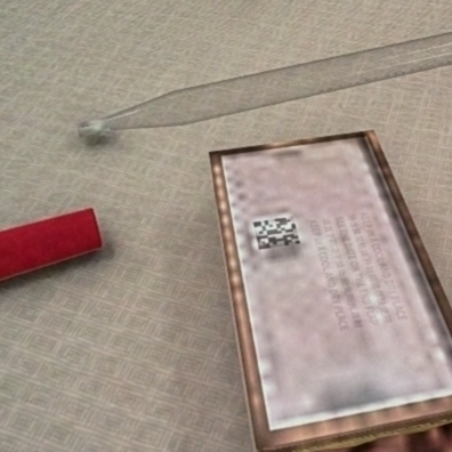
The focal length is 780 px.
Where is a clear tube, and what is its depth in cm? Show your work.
Position in the image: (443, 49)
Endpoints: (316, 60), (324, 93)
Span in pixels = √((324 - 316)² + (93 - 60)²) = 34 px
Physical span ≈ 1.4 cm
Depth = focal length × physical span / span in pixels = 780 × 1.4 / 34 = 32.1 cm
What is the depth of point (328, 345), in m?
0.202
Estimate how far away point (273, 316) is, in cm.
20.9
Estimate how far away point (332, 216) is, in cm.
23.9
